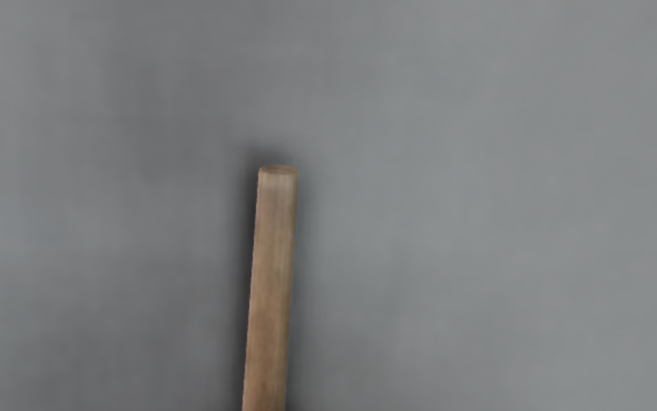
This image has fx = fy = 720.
measured depth of the spot at [649, 324]: 0.12m
the spot at [540, 282] distance from viewpoint: 0.11m
the spot at [364, 263] depth value: 0.11m
the spot at [341, 49] depth value: 0.10m
camera range to the spot at [472, 58]: 0.10m
the spot at [472, 58] ↔ the spot at [540, 282] distance: 0.04m
